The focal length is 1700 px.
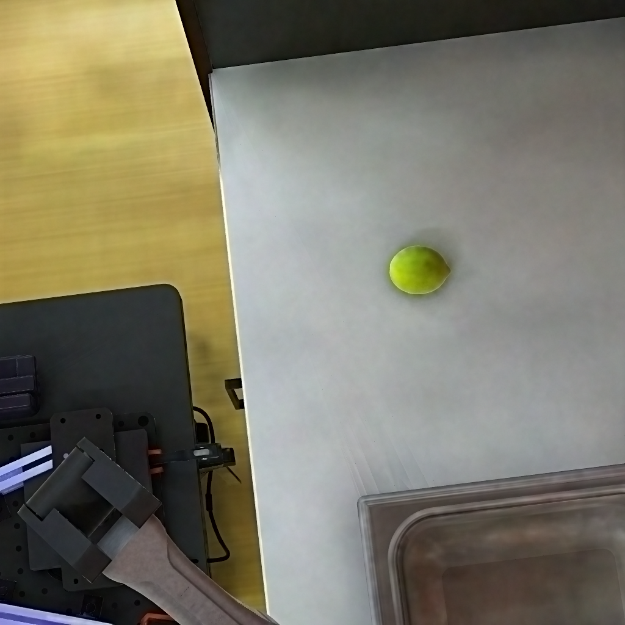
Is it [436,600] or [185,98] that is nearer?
[436,600]

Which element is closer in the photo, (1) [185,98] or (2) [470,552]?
(2) [470,552]

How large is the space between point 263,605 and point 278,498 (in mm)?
865

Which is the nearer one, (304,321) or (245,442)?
(304,321)

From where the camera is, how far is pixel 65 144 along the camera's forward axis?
2.889 metres

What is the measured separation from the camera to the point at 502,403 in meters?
1.877

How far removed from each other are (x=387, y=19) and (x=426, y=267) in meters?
0.287

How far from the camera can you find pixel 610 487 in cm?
184.6

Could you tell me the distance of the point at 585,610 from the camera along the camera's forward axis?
6.328 feet

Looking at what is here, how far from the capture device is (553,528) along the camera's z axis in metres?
1.942

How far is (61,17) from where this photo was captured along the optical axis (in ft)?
9.665

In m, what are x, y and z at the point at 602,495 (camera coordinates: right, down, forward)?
(0.315, 0.199, 1.846)

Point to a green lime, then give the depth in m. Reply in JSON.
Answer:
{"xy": [432, 268], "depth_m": 1.865}

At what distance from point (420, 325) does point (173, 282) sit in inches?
38.85

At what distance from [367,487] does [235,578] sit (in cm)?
88.9

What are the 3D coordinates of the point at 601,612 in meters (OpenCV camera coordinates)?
(0.328, 0.340, 1.927)

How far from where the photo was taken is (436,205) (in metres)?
1.936

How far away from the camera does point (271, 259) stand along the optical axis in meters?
1.929
